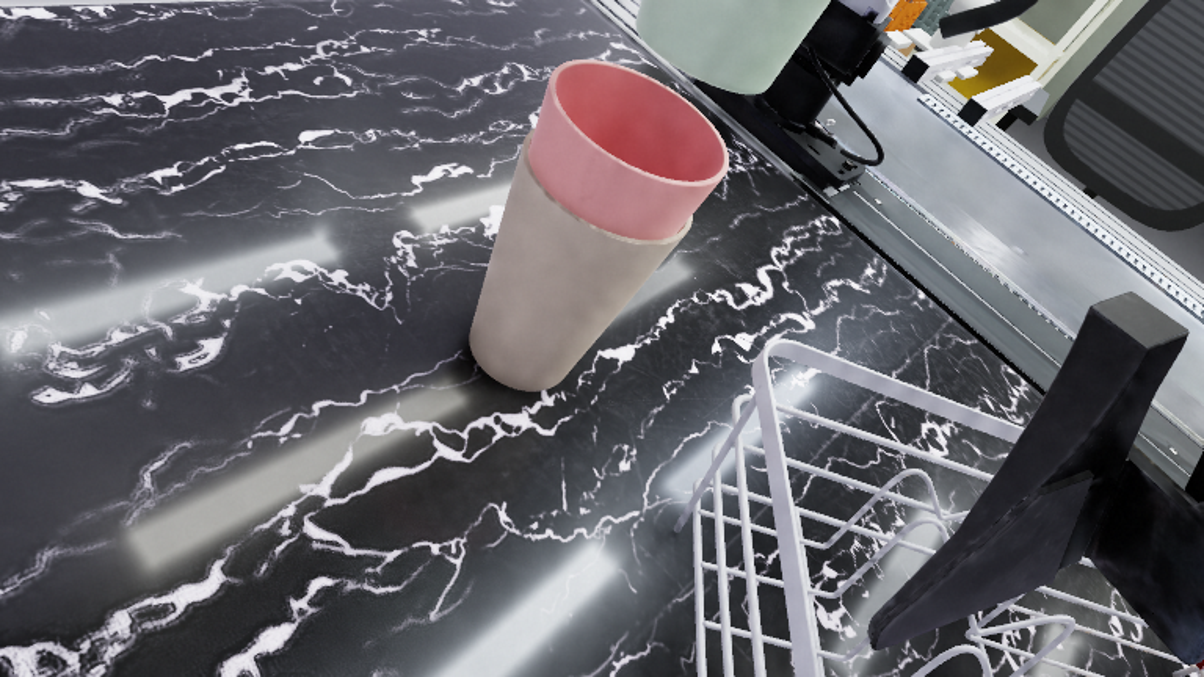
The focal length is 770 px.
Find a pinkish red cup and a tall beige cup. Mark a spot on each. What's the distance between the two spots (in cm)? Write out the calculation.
Pinkish red cup: at (624, 146), depth: about 39.0 cm
Tall beige cup: at (565, 303), depth: about 36.6 cm
Difference across the image: about 8.6 cm
Depth difference = 39.0 - 36.6 = 2.4 cm
Distance = sqrt(difference across the image^2 + depth difference^2) = sqrt(8.6^2 + 2.4^2) = 8.9 cm
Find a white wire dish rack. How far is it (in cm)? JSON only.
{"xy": [805, 605], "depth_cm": 25.6}
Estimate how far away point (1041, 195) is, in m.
1.041
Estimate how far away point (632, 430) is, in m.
0.443
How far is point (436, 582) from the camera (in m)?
0.334
